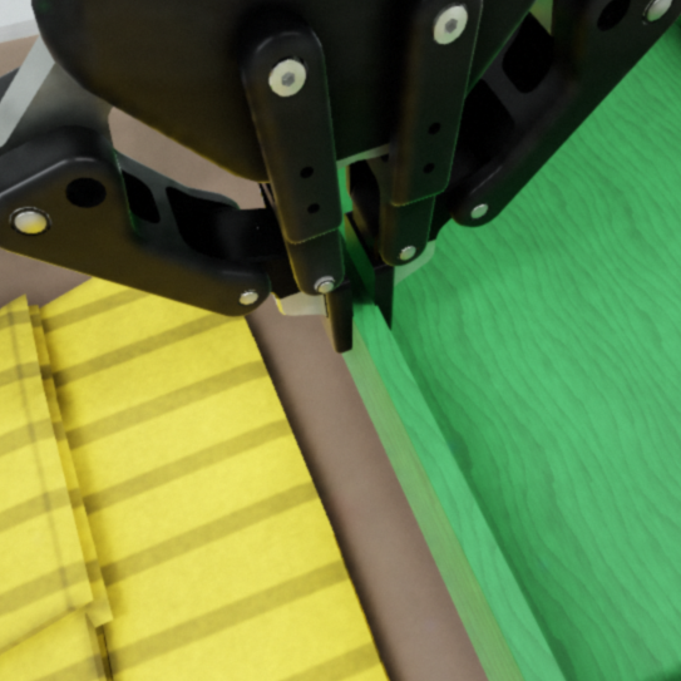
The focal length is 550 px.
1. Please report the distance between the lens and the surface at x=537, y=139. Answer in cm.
12.0 cm
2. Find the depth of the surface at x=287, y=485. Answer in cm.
18.9 cm
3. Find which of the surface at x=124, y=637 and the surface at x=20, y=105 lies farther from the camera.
the surface at x=124, y=637
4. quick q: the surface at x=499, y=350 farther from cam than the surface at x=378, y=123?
yes
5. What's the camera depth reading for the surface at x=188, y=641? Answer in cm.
16.5 cm
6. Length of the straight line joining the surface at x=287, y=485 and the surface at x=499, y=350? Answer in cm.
8.7 cm
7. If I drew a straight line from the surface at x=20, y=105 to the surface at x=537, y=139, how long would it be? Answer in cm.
9.6 cm
